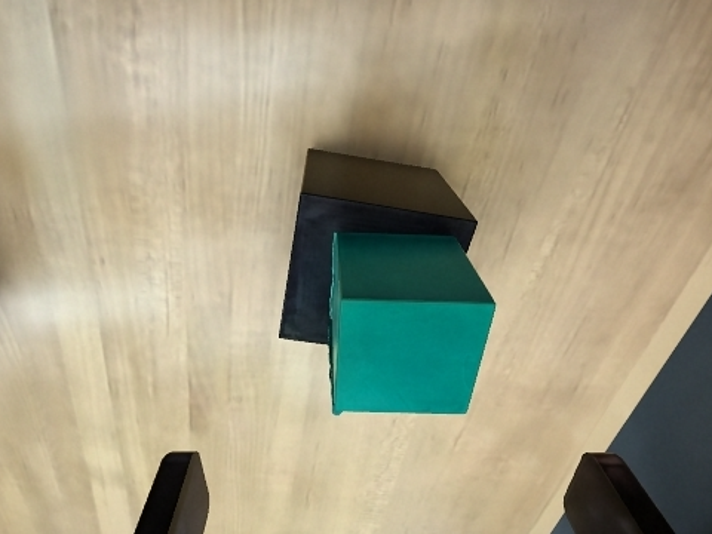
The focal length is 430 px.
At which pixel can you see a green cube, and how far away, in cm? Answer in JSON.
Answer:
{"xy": [389, 313], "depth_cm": 12.2}

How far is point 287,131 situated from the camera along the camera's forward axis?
0.20 metres

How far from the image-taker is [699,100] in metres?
0.21

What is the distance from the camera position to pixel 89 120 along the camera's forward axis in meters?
0.20

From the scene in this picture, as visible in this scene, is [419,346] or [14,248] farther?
[14,248]

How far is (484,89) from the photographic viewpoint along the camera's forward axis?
0.20m

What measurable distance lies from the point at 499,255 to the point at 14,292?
28.0 cm

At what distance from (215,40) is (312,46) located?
0.04 meters

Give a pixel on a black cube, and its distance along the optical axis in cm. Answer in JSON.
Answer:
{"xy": [371, 208], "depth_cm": 15.4}

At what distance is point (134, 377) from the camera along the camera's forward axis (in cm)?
27.4

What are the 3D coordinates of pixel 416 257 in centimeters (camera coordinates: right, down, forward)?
(1.9, -0.3, 14.4)

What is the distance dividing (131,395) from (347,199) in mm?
226

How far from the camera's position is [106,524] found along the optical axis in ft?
1.15

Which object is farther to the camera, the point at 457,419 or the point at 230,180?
the point at 457,419

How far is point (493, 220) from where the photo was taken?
0.23 m

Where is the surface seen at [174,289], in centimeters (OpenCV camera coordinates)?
(-10.6, 1.3, 24.3)

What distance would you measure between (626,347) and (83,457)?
1.269 feet

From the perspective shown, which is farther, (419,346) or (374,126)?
(374,126)

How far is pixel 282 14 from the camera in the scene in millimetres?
181
